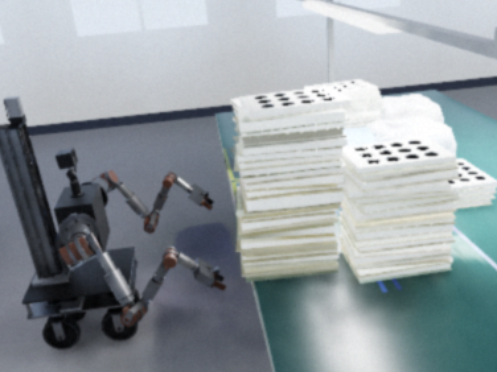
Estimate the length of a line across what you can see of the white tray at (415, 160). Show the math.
True span ~ 33.2 cm
Edge pixels: (345, 162), (446, 150)
Apparent span = sqrt((446 - 345)**2 + (162 - 150)**2) = 102 px
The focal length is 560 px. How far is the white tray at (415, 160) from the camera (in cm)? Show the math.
Depth = focal length * true span / apparent span = 560 * 33.2 / 102 = 182.3 cm
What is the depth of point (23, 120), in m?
2.543
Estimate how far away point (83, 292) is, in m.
2.777
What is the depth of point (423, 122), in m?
2.878
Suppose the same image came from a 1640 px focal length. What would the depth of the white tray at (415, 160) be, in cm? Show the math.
Depth = focal length * true span / apparent span = 1640 * 33.2 / 102 = 533.8 cm
